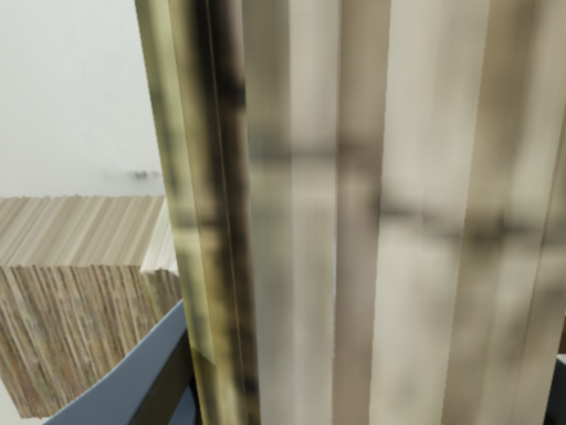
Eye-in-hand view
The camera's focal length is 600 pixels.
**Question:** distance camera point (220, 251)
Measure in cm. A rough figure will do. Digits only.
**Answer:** 9

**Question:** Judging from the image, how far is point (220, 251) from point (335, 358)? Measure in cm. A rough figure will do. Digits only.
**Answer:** 3

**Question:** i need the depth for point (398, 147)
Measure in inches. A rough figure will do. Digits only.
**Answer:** 2

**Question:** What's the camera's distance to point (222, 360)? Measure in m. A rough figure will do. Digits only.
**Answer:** 0.10

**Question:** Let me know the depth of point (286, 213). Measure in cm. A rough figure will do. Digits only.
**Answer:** 5

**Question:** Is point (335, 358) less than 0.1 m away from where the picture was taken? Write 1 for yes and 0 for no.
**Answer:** 1

